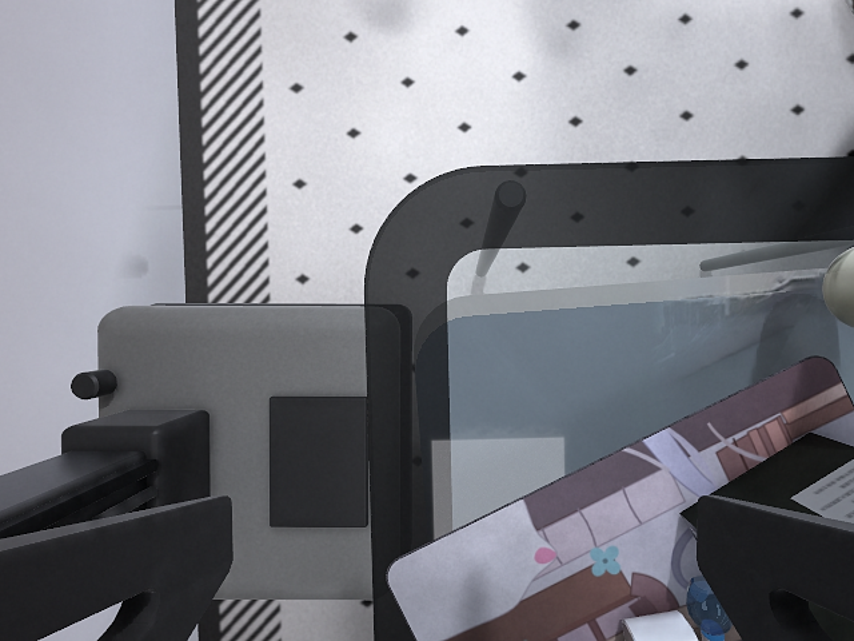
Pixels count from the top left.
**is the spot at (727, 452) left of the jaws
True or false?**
false

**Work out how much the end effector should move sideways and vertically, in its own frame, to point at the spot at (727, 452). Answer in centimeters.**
right: 19.7 cm and down: 6.3 cm

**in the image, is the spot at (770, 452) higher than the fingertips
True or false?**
true

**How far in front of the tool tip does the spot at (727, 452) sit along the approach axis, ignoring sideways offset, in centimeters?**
17.5 cm

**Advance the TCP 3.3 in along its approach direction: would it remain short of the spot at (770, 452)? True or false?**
true

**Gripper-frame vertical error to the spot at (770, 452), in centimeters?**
down: 6.3 cm

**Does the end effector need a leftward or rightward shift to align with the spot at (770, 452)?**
right

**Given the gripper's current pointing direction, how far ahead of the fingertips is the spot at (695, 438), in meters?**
0.175 m

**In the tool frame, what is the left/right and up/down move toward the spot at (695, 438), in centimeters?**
right: 17.3 cm and down: 5.3 cm

